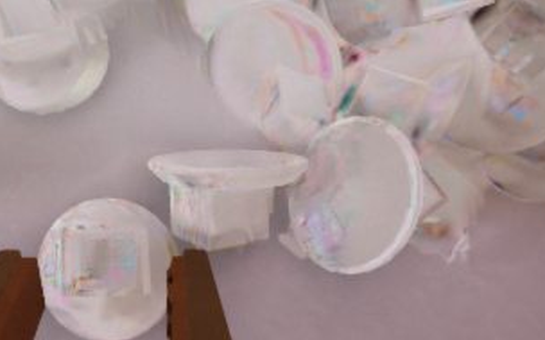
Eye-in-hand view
How far back from the lens is the white plastic disc cap @ (72, 77)?
[a] 4.9 cm [b] 2.4 cm [c] 20.1 cm [d] 9.9 cm
d
Is pixel (334, 292) or is pixel (391, 247) the farther one from the camera?
[a] pixel (391, 247) [b] pixel (334, 292)
b
Depth of pixel (171, 181) from the viewer?
[a] 4.1 cm [b] 8.1 cm
b
Can you estimate how far pixel (24, 181) is from the white plastic disc cap @ (72, 77) (cm)?
2.9 cm.
Camera-to-pixel (173, 290) range?
[a] 10.7 cm [b] 6.8 cm
b
Could you tell me how far apart pixel (173, 290) and pixel (334, 292) really are?
[a] 24.9 cm [b] 8.5 cm [c] 5.0 cm [d] 14.6 cm
c
